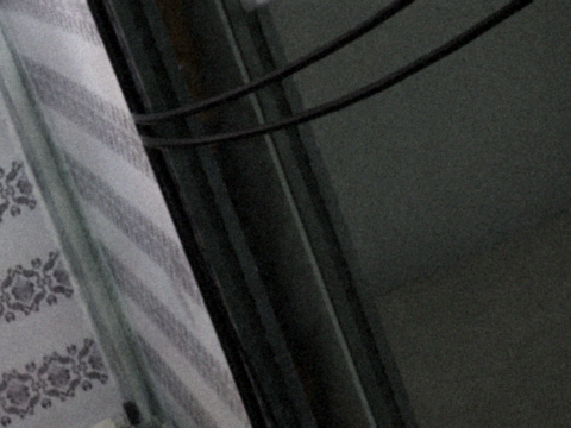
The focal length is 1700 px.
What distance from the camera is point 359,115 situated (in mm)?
2388

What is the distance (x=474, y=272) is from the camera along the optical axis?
92.48 inches

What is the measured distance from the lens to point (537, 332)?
2.070 metres

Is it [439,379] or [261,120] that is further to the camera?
[439,379]

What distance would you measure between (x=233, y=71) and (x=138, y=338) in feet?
3.615

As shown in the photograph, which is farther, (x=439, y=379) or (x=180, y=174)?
(x=439, y=379)

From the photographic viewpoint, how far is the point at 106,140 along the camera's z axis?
175.8 centimetres

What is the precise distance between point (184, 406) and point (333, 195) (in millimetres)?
905

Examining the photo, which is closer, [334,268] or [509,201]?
[334,268]

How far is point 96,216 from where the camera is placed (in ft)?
7.113

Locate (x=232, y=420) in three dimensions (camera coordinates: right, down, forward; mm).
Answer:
(-54, 209, 1721)

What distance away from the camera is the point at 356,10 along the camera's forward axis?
2360 mm

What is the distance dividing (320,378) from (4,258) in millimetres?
965

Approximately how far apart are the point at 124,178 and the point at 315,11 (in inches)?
26.59

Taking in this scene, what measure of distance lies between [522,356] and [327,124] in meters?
0.516

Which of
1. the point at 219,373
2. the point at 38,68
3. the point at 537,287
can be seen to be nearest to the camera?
the point at 219,373

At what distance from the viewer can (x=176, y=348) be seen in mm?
1943

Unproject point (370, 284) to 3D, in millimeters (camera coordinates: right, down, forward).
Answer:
(122, 102, 2436)

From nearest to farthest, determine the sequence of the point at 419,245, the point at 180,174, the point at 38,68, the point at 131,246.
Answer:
1. the point at 180,174
2. the point at 131,246
3. the point at 38,68
4. the point at 419,245

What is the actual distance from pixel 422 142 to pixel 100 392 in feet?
1.893

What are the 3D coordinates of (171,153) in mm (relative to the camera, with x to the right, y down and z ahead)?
(-81, -43, 1214)

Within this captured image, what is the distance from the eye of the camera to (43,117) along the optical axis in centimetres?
223.2

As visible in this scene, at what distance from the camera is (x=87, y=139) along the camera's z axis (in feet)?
6.296
